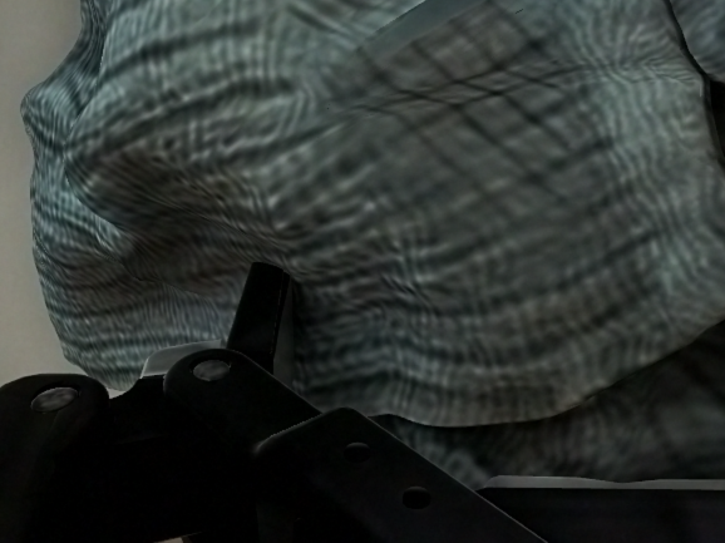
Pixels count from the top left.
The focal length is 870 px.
Which side of the fingers is point (13, 222) on, and how far over, in mm?
left: 124 mm
How far apart are the jaw tips and point (60, 285), in mm?
101 mm
If the hand keeps moving straight where it points, how far until the fingertips are level with point (13, 222), in mm?
60 mm
